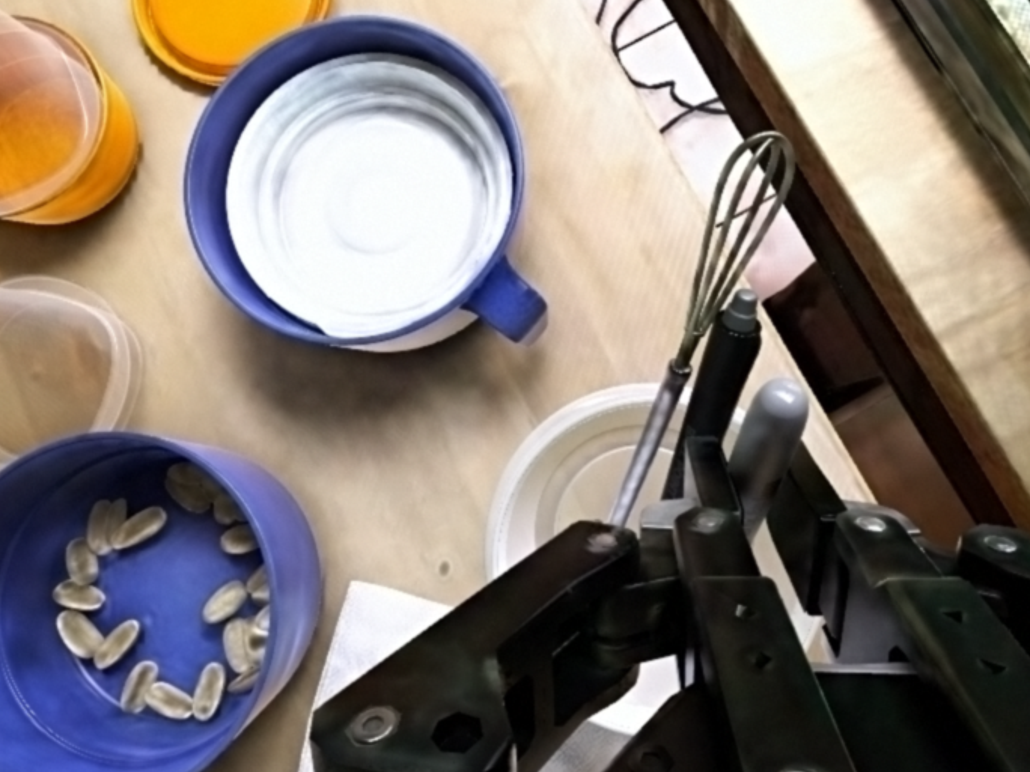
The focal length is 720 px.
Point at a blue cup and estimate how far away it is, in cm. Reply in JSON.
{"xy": [326, 36], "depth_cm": 23.6}
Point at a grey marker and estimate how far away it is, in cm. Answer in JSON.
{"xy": [788, 402], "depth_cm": 12.3}
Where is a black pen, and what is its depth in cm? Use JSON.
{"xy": [723, 372], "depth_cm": 16.8}
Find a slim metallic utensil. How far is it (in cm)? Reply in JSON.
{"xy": [631, 494], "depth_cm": 20.5}
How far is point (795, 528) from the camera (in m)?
0.14
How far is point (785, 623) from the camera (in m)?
0.09
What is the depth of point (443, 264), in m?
0.25
